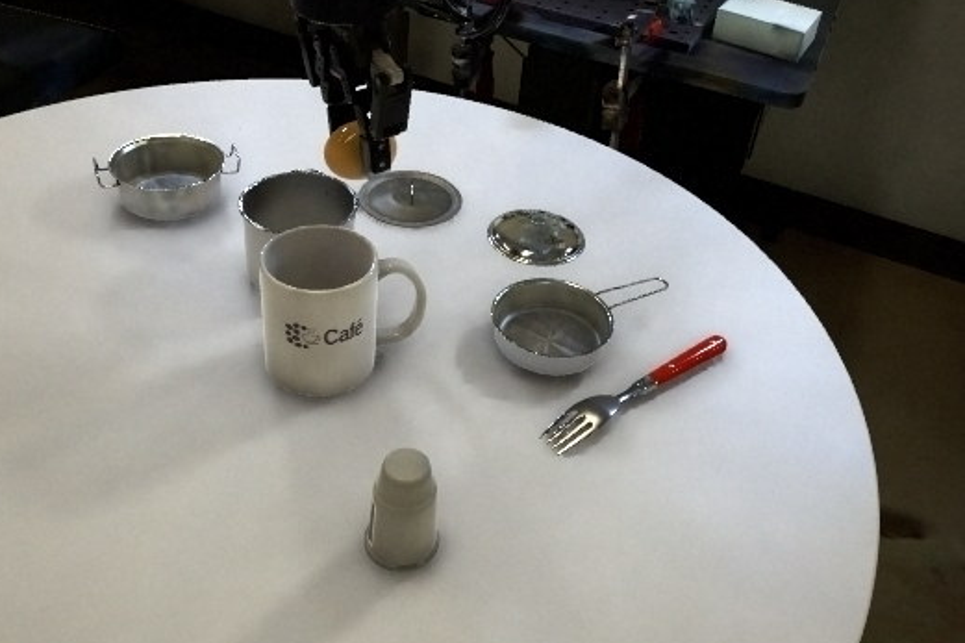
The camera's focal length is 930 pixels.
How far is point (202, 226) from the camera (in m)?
0.836
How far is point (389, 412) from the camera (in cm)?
67.6
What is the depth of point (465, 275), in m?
0.821
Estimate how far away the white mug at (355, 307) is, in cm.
68.6
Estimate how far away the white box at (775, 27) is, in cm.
114.2
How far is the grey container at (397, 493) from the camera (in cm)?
54.1
